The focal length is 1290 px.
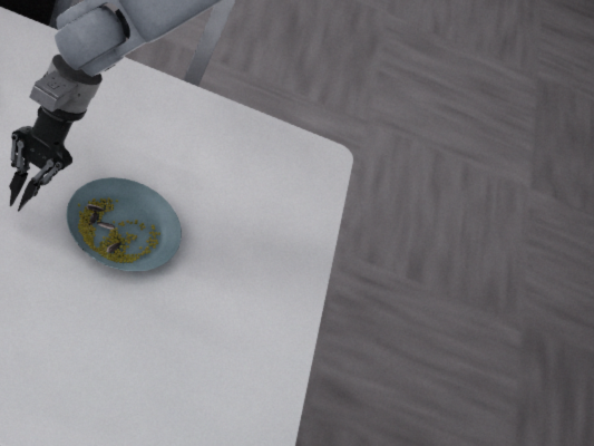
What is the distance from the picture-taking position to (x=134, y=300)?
6.391 feet

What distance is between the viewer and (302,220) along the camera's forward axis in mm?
2179

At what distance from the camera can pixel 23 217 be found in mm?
1970

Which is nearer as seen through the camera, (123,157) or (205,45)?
(123,157)

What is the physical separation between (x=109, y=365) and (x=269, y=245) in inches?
14.92

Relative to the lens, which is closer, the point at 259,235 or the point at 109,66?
the point at 109,66

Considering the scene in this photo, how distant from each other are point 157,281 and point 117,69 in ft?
1.481

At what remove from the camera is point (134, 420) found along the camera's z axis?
5.962 ft

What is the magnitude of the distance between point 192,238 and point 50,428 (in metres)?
0.433

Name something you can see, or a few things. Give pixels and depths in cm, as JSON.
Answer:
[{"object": "blue green plate", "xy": [147, 201], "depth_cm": 206.4}]

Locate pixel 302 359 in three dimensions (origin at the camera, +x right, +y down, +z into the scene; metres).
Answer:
(0.009, 0.211, 1.994)

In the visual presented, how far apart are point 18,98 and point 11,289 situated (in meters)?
0.386

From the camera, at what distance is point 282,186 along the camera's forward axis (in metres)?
2.212

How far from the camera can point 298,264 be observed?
2.113 metres

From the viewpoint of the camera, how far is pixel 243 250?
6.856 feet

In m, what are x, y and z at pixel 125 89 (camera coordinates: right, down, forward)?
(-0.296, -0.229, 2.221)

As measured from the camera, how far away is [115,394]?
1833 mm

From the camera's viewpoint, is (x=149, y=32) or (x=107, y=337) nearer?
(x=149, y=32)
